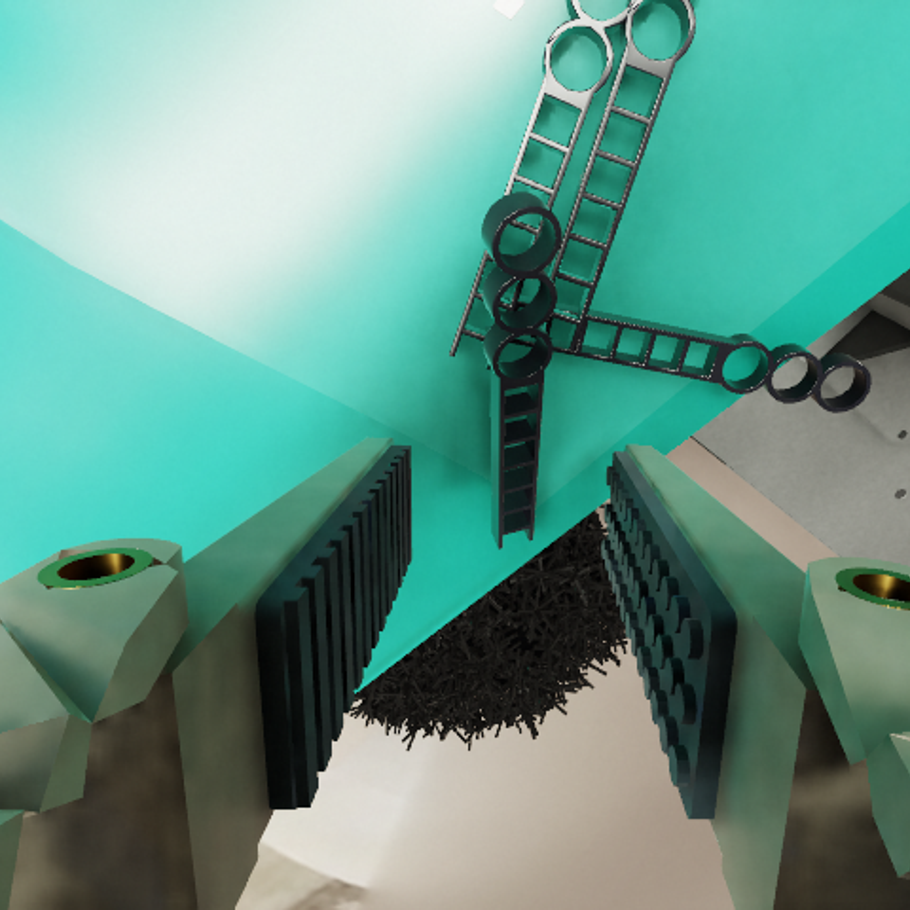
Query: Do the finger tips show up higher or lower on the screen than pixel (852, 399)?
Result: lower
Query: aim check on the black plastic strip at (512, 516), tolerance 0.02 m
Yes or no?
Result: yes
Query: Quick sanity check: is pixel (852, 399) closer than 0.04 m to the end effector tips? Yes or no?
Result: no
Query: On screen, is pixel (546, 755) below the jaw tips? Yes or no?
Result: yes
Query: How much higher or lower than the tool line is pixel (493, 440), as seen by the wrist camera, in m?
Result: up by 0.008 m
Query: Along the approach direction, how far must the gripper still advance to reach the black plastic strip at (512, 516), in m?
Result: 0.024 m
